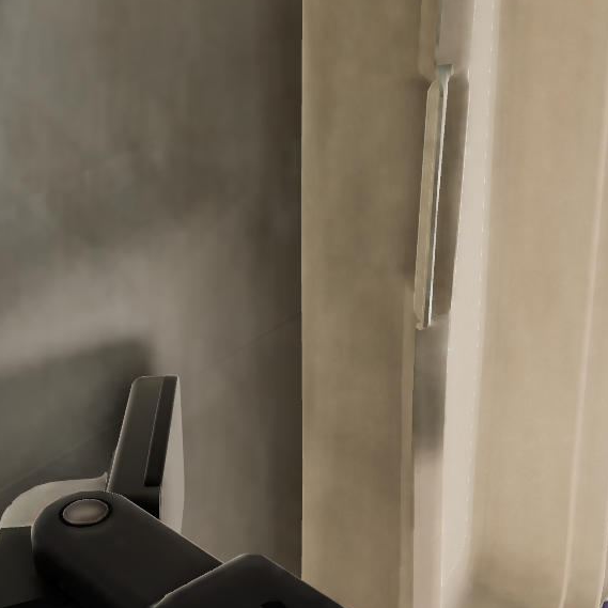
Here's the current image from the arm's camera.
Is the point at 603,164 to the gripper's left or to its right? Right
the point at 533,247 less than 20 centimeters from the end effector fingertips Yes
Vertical offset of the point at 603,164 w.r.t. gripper axis, end-effector frame. 2.0 centimeters up
How far forward until the jaws are level with the point at 603,164? 8.3 centimeters
